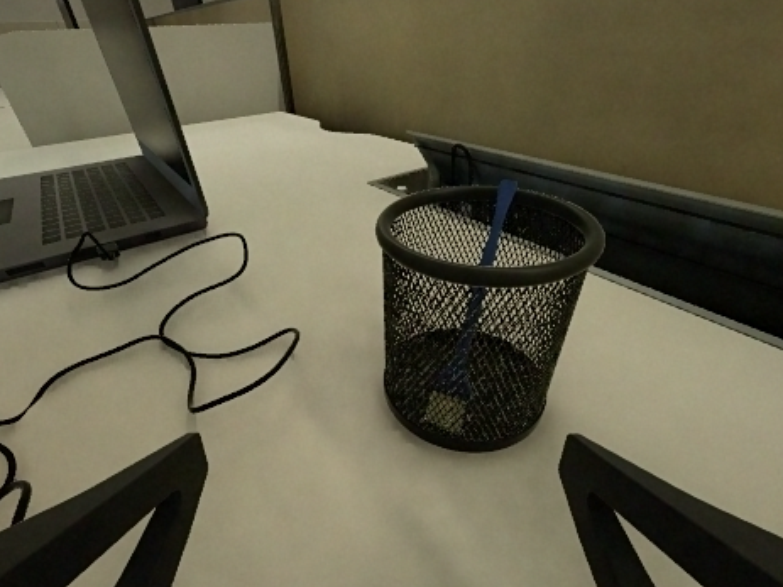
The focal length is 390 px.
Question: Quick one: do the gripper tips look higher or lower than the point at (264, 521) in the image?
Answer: higher

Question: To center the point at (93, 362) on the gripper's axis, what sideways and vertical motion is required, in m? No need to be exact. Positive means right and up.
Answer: -0.18, -0.05

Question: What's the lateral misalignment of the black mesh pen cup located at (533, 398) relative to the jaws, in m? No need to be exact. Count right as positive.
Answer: 0.07

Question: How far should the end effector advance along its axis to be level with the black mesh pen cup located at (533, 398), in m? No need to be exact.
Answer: 0.06

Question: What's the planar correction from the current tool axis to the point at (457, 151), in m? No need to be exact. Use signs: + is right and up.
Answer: 0.09, 0.06

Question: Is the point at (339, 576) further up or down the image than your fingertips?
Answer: down

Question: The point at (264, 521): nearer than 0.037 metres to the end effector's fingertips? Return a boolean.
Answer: false

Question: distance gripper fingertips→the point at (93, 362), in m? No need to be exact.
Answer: 0.22

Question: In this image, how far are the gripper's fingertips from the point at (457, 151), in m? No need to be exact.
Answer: 0.41

